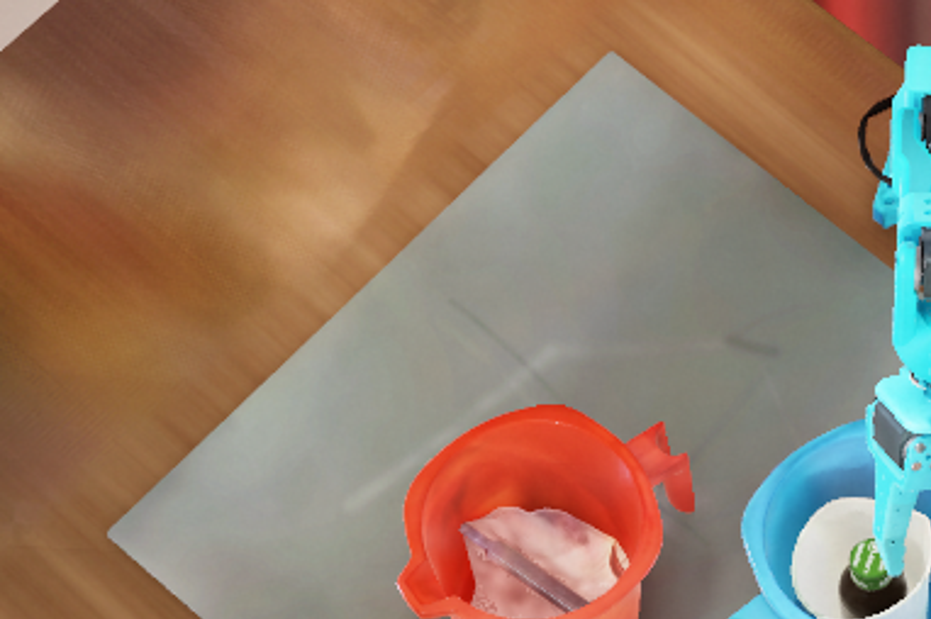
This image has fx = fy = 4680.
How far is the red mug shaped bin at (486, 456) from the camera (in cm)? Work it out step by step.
Real size: about 13.1 cm
Edges: (424, 467), (647, 574)
Size in the image = sqrt((647 - 424)^2 + (574 - 467)^2) = 247 px
Distance from the camera = focal length * real size / size in the image = 4680 * 13.1 / 247 = 248.2 cm
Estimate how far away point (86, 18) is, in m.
2.652
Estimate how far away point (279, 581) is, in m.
2.487
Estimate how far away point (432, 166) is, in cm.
259.9
